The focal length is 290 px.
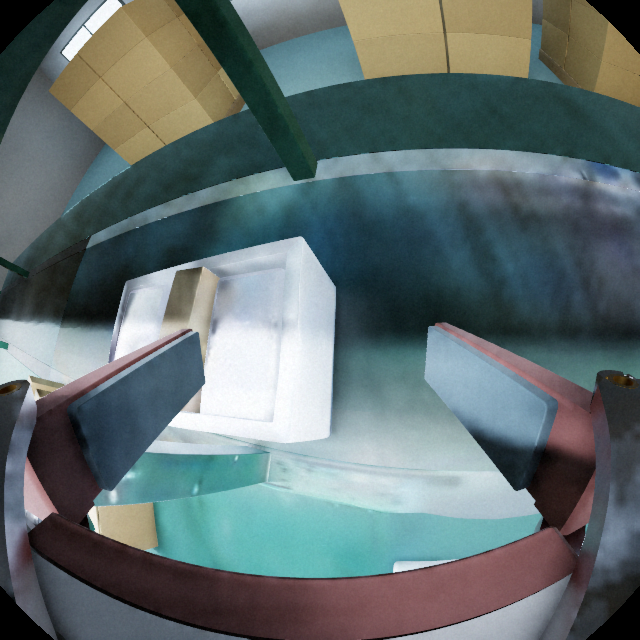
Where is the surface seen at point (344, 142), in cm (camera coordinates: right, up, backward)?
(4.2, 30.5, -42.6)

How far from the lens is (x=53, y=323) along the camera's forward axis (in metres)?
0.641

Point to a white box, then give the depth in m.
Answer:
(304, 405), 0.221 m

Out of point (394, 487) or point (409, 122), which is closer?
point (394, 487)

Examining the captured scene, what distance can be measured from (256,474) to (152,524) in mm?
251

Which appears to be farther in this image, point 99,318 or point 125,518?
point 99,318

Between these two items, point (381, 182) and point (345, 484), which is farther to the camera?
point (381, 182)

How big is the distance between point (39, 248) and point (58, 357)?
3.913 ft

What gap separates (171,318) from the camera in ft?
0.837

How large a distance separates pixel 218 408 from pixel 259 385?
0.047m

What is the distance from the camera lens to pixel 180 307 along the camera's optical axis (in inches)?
10.05

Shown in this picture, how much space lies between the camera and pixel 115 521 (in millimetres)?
255

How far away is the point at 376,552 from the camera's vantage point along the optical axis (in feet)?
0.753

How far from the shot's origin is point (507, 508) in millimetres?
202

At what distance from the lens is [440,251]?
0.313m

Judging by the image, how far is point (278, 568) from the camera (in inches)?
9.88

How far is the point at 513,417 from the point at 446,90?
0.636 meters

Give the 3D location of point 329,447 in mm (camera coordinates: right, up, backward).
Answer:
(10, -136, -286)
